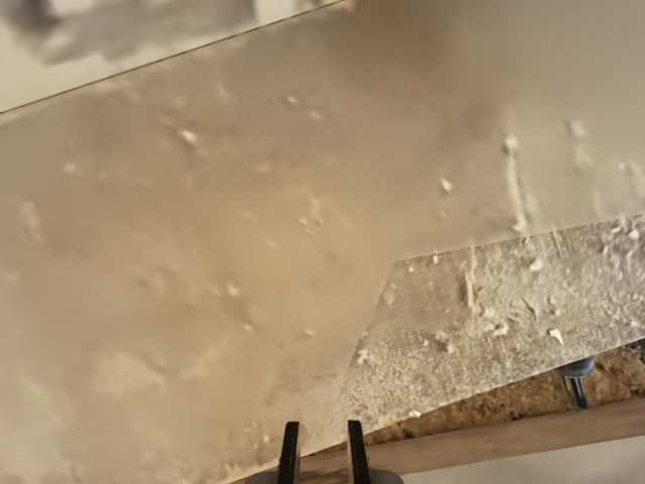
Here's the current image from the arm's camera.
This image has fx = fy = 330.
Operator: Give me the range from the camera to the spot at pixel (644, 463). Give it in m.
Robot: 0.332 m
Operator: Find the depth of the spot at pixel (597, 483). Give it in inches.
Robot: 13.3 in
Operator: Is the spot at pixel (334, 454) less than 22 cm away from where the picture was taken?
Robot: Nope
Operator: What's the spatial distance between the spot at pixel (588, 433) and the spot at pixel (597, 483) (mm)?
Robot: 47 mm
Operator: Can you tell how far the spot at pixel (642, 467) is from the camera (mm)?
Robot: 332 mm
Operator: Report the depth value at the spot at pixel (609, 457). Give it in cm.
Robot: 33.4 cm
